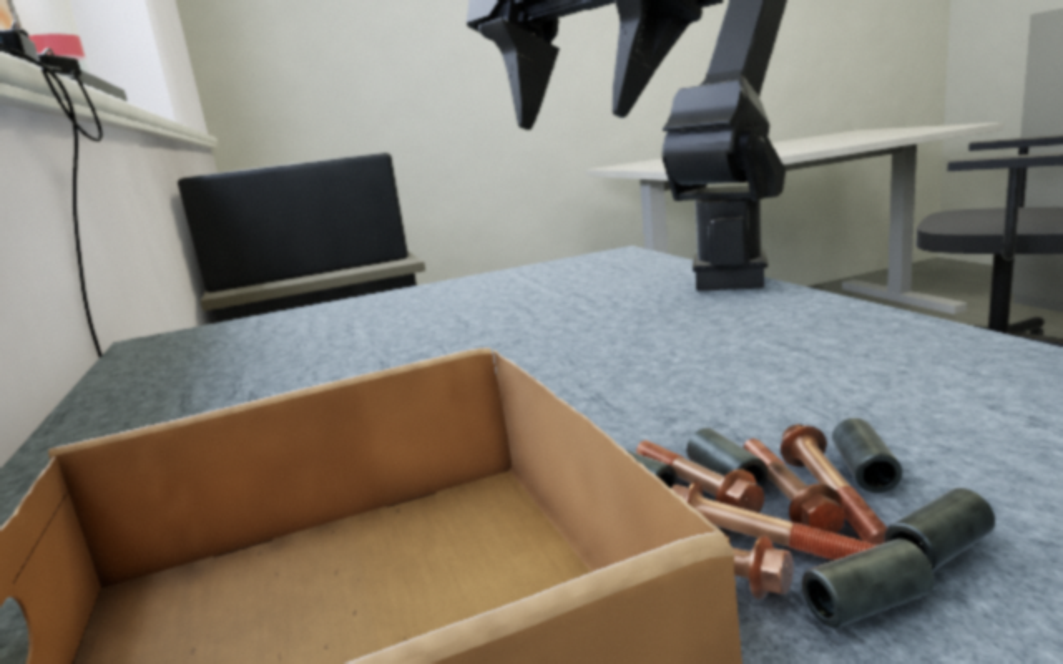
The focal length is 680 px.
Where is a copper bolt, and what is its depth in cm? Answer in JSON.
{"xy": [769, 565], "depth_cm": 22.0}
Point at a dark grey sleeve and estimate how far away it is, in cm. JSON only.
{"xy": [859, 581], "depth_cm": 20.8}
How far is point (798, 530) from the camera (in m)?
0.244
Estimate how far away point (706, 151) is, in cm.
56.5
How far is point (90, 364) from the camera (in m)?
0.631
